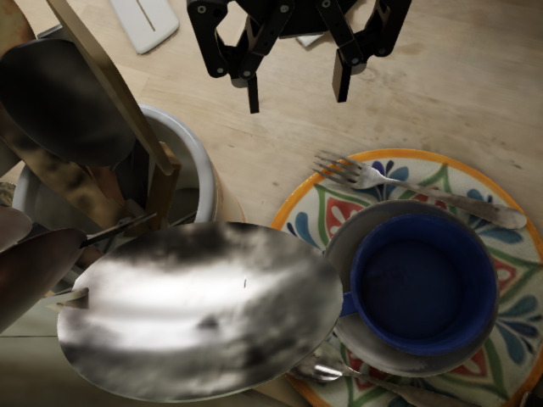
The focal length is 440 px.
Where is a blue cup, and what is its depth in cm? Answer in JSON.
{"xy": [424, 298], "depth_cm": 38.1}
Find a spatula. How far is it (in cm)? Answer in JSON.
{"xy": [138, 40], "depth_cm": 53.1}
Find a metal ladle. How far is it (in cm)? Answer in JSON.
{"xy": [177, 315], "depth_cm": 15.8}
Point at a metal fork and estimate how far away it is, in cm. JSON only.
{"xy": [511, 215], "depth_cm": 40.5}
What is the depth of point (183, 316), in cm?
15.8
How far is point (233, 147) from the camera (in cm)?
48.0
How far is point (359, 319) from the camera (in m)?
0.39
